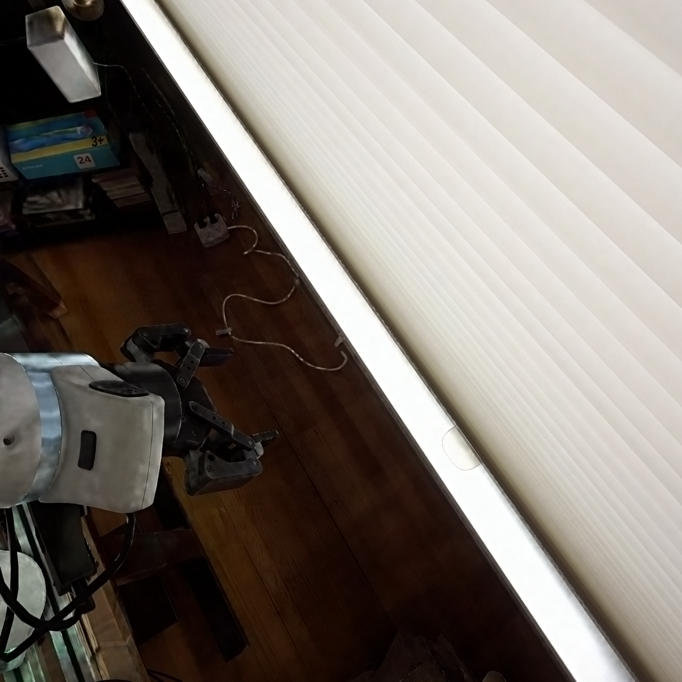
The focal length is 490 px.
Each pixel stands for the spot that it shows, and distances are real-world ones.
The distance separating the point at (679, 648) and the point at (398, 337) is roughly 15.5 in.
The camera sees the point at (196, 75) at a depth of 41.4 in.
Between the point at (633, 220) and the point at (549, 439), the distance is 8.7 in.
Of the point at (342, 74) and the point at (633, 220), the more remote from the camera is the point at (342, 74).
